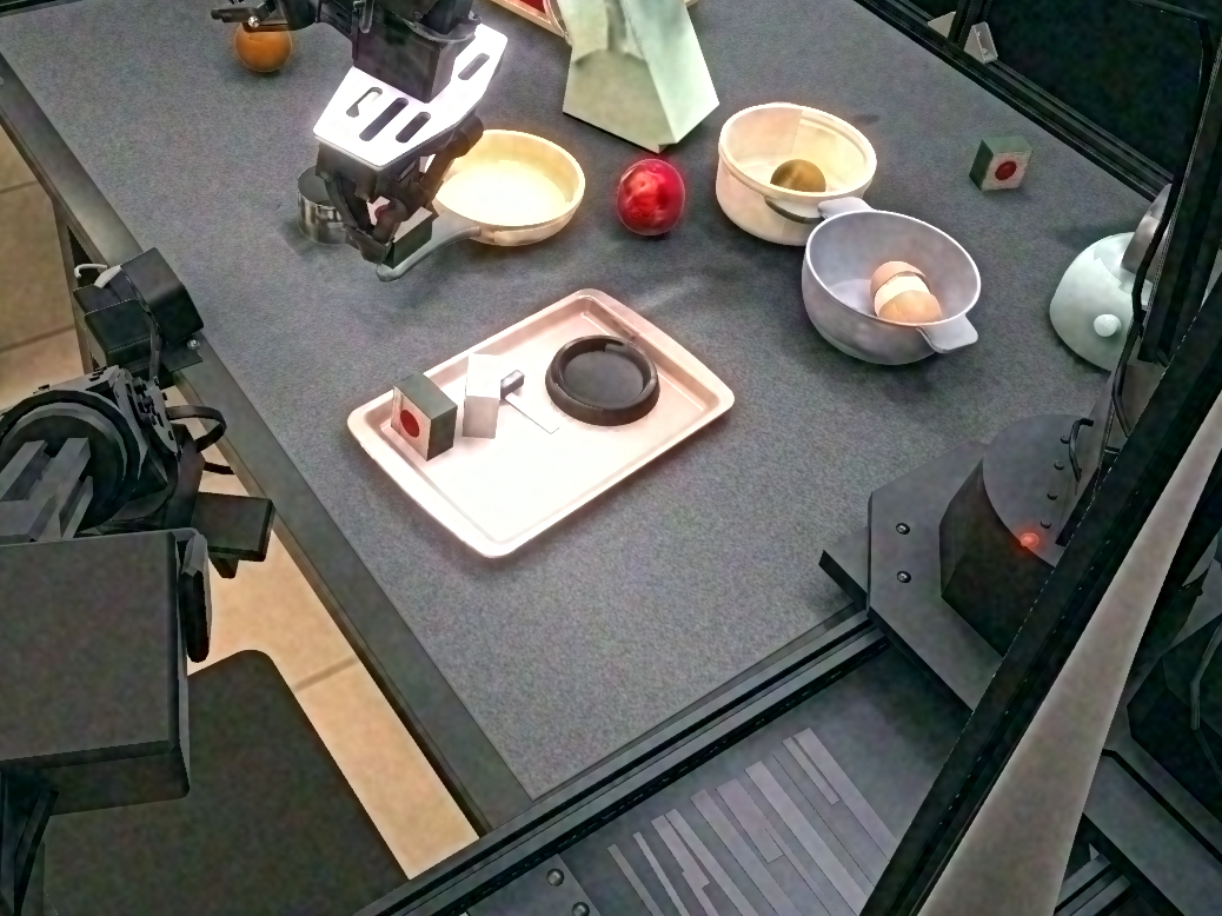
### What's the black round dish located at 600,370's width? Measure in centimetres. Tell me briefly.
Roughly 7.3 cm.

### Now find how far the white block located at 487,383 is from the red round toy located at 653,206. Measure in centimetres. Tell me briefly.
Roughly 22.7 cm.

### how wide would u say the red round toy located at 653,206 is
Measure in centimetres. Tell me briefly.
Something like 5.0 cm.

